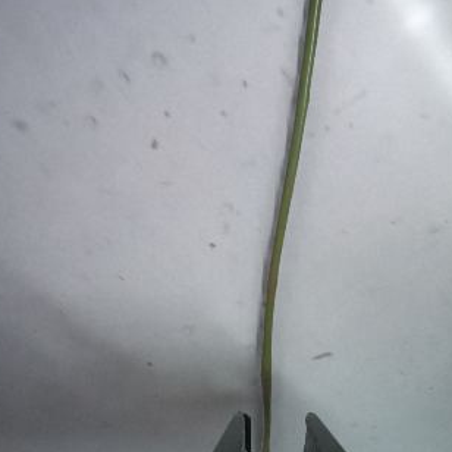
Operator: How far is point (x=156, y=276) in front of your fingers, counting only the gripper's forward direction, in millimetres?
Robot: 9 millimetres
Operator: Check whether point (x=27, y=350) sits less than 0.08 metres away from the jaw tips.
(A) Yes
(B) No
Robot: B
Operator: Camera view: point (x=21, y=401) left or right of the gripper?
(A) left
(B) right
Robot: A
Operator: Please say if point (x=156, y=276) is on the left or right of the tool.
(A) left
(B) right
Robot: A
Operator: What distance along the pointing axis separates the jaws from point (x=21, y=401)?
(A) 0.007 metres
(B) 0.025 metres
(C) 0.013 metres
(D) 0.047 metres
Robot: B
